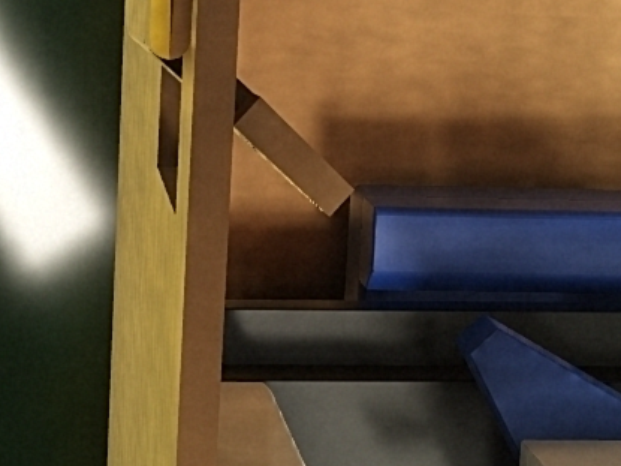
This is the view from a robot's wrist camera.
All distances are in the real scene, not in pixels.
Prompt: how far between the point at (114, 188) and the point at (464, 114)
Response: 4.2 cm or so.

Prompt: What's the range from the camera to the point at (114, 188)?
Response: The point at (114, 188) sits about 18.9 cm away.

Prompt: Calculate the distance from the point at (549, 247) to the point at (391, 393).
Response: It's about 2.4 cm.

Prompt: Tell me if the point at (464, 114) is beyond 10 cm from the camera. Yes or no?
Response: Yes.

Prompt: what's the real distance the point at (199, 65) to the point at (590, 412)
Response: Roughly 9.3 cm.

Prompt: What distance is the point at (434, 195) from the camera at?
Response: Roughly 18.4 cm.

